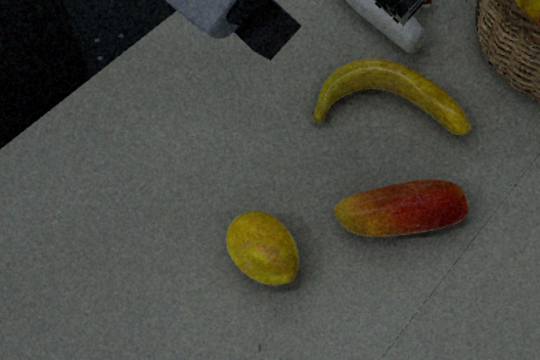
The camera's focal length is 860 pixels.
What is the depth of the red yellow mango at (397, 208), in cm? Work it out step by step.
Physical size ≈ 11.7 cm
Edge pixels: (336, 217), (467, 199)
Apparent size = √((467 − 336)² + (217 − 199)²) = 132 px
Distance = focal length × physical size ÷ apparent size = 860 × 11.7 ÷ 132 = 76.2 cm
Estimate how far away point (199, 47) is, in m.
0.889
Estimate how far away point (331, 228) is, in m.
0.776
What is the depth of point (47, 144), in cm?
80.7
